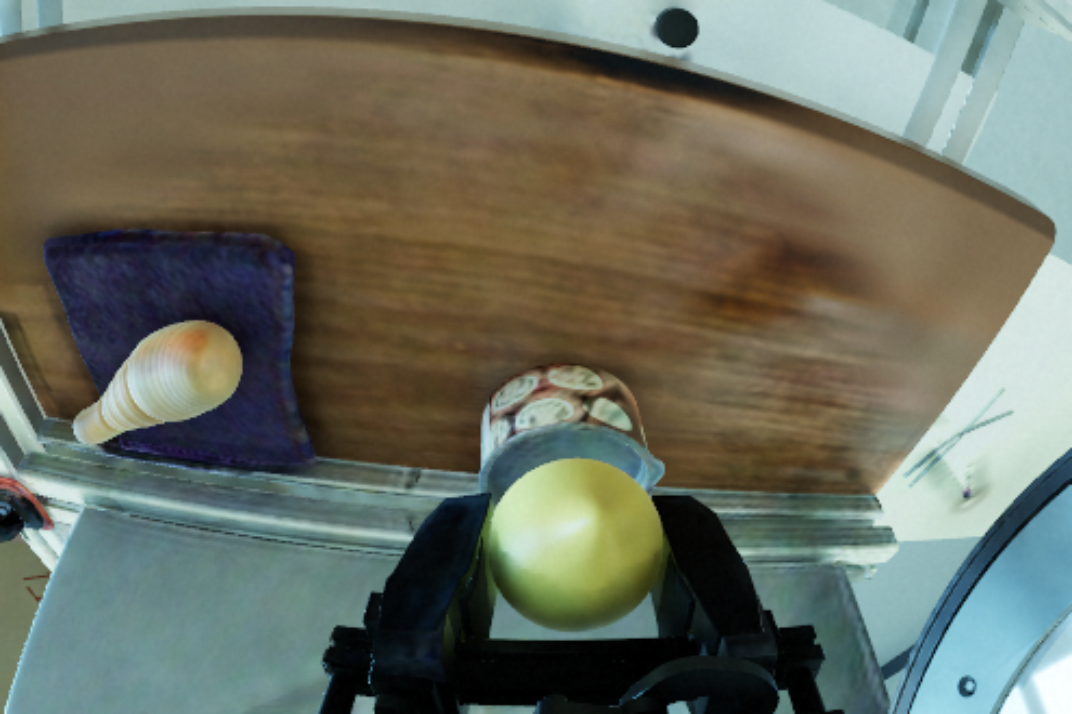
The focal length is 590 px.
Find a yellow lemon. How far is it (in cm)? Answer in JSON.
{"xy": [598, 567], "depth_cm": 10.9}
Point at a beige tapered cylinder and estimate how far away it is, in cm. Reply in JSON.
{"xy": [144, 384], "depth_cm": 15.5}
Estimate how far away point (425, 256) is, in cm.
18.3
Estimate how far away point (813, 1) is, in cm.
14.6
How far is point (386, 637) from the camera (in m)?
0.096
